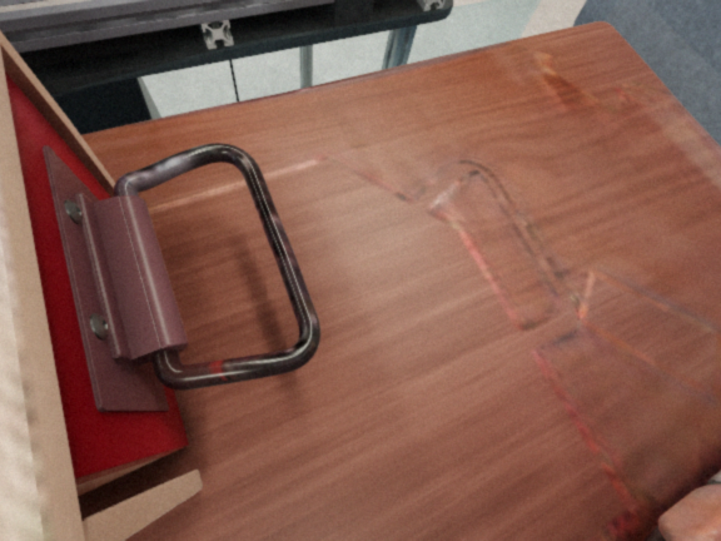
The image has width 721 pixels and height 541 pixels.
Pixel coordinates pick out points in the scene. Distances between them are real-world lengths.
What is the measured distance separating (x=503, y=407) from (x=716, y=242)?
0.177 metres

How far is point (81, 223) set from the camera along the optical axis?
108mm

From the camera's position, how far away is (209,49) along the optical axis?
0.258 meters

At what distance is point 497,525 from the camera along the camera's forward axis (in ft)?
0.472

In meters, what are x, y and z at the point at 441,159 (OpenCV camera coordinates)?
(0.049, -0.067, 0.215)

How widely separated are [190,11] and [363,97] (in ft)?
0.440

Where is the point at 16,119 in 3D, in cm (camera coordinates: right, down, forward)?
(-9.7, -4.2, 9.5)

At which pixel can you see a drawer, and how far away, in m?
[105, 378], 0.088 m

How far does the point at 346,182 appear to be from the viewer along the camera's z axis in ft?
0.652

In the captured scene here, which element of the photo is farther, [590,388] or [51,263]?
[590,388]

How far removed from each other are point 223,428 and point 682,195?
0.297 metres

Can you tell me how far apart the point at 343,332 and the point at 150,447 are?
8.7 cm

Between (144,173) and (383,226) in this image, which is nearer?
(144,173)

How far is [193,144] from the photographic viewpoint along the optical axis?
7.65 inches

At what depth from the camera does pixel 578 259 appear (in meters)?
0.200

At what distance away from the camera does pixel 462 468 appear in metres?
0.150

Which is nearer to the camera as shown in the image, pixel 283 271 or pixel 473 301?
pixel 283 271

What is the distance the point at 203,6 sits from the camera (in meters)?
0.235
